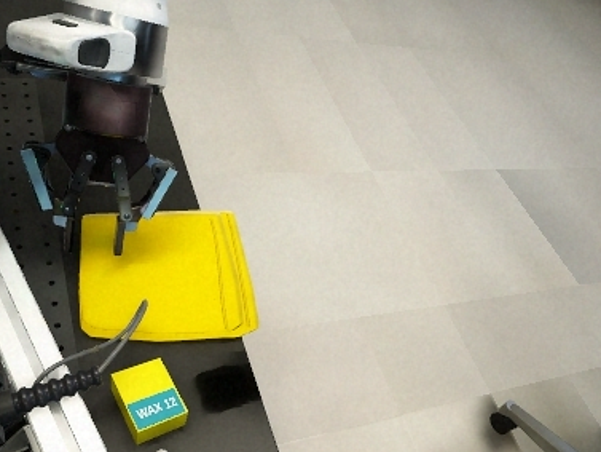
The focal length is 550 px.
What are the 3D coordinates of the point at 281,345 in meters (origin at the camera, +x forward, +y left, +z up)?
(1.436, 0.049, -0.314)

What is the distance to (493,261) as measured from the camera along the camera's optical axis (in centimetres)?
187.9

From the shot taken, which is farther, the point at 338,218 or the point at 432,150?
the point at 432,150

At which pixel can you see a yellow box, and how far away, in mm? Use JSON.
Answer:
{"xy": [147, 409], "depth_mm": 480}

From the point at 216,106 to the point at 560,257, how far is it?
1.386 m

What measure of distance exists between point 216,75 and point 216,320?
1765 millimetres

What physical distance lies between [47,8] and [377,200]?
49.37 inches

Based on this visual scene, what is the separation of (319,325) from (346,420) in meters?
0.278

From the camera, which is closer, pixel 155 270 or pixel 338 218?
pixel 155 270

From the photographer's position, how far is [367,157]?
6.868 feet

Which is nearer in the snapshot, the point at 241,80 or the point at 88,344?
the point at 88,344

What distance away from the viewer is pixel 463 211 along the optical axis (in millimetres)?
2022

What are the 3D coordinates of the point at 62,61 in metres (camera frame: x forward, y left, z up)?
(0.435, 0.180, 0.125)

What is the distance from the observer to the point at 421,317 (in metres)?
1.624

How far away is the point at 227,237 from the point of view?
0.673 m

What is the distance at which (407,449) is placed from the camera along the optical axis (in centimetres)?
132.3

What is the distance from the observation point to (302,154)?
6.570ft

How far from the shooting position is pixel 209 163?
184.1 centimetres
